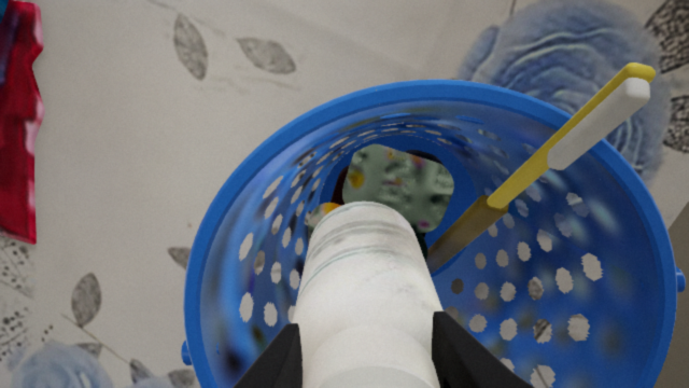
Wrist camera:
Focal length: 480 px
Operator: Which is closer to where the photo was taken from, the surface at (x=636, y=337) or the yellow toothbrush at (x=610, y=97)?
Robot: The yellow toothbrush at (x=610, y=97).
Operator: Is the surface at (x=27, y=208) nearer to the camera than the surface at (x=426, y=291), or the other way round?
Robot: The surface at (x=426, y=291).
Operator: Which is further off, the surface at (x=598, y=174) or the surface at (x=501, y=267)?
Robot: The surface at (x=501, y=267).
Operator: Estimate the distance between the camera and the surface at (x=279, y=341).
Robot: About 0.103 m.
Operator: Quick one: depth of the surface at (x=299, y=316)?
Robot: About 0.123 m.
